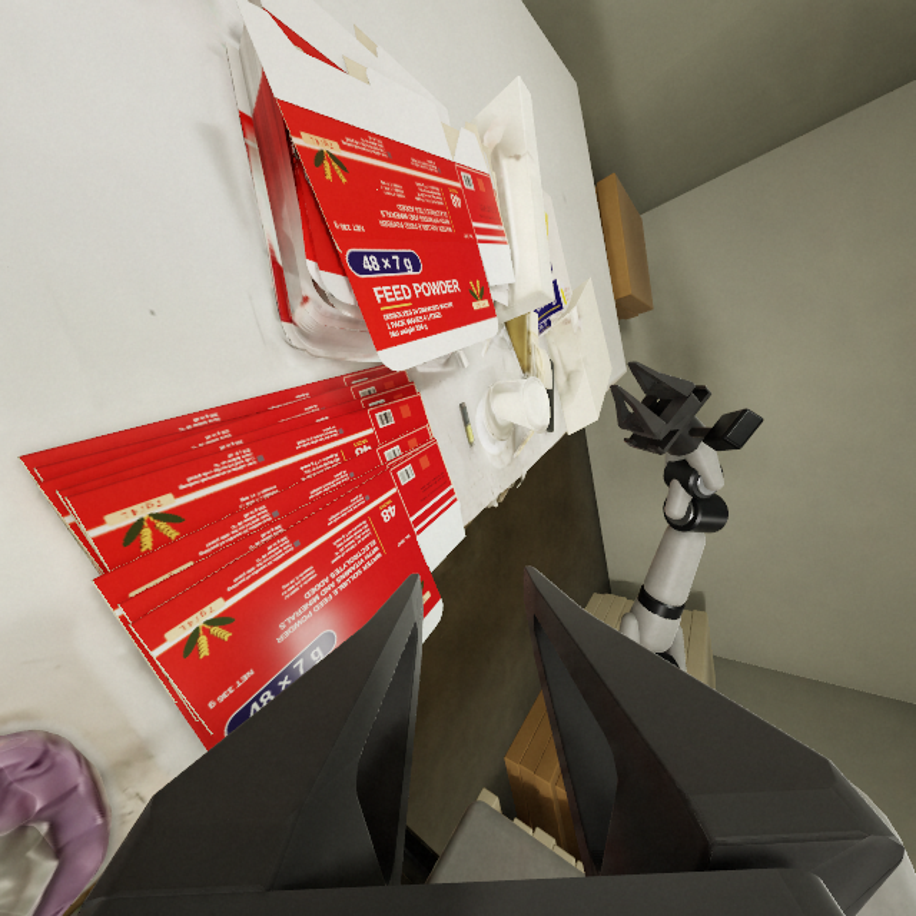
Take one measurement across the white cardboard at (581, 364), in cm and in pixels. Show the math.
Physical span ≈ 28.2 cm
Endpoints: (568, 307), (594, 422)
Span in the image = √((594 - 568)² + (422 - 307)²) = 118 px
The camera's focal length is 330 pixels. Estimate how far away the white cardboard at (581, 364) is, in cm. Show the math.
Distance = focal length × physical span / span in the image = 330 × 28.2 / 118 = 78.9 cm
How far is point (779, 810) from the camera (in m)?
0.033
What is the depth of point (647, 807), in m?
0.042
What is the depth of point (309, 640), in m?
0.295
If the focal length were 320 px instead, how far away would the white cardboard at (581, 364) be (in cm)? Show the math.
Distance = focal length × physical span / span in the image = 320 × 28.2 / 118 = 76.5 cm
